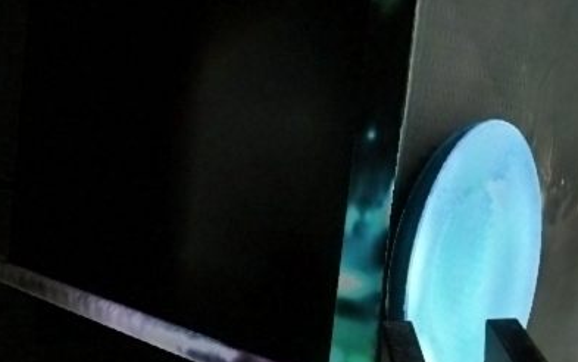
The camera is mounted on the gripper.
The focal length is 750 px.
Measured from the camera, the farther of pixel [391, 296] and pixel [518, 295] is pixel [518, 295].
The nearer to the camera, of pixel [402, 224] and pixel [46, 167], is pixel [402, 224].
The range from the camera to pixel [9, 303] is 0.945m.
Looking at pixel [68, 196] and pixel [422, 80], the camera sits closer to pixel [422, 80].
